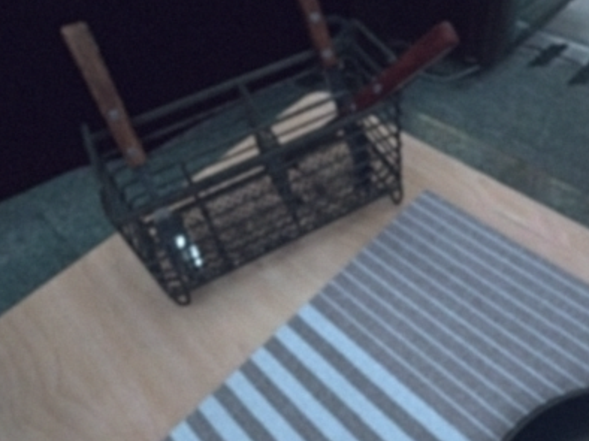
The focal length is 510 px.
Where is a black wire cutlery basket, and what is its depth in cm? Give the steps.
Position in the image: (205, 183)
Edge pixels: (112, 224), (403, 110)
Span in the image = √((403 - 112)² + (224 - 110)²) = 313 px
Actual span ≈ 20.7 cm
Depth = focal length × actual span / span in the image = 510 × 20.7 / 313 = 33.7 cm
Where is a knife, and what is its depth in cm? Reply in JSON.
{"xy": [426, 50], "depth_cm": 30.4}
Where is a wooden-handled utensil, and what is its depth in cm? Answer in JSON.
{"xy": [87, 60], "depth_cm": 32.4}
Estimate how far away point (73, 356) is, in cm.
37.3
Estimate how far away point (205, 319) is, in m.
0.39
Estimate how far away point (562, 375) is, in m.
0.33
